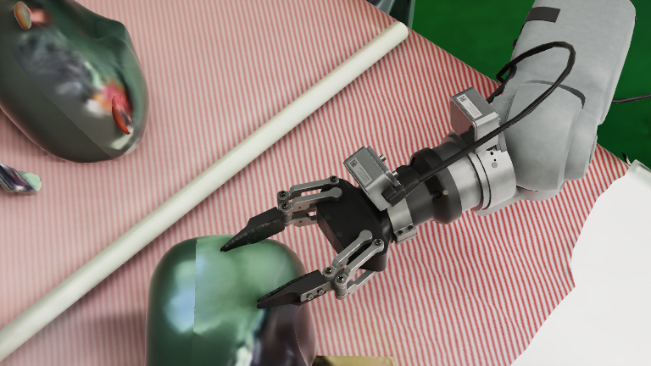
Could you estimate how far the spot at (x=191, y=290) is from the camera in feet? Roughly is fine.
5 feet
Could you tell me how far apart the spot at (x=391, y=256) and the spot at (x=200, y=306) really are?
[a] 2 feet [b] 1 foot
b
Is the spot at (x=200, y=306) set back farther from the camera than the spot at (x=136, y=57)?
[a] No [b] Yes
a
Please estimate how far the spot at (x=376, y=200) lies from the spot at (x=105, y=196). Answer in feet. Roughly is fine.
1 foot
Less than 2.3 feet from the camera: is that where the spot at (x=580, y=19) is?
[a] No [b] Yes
a
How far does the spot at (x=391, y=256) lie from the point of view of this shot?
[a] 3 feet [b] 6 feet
b
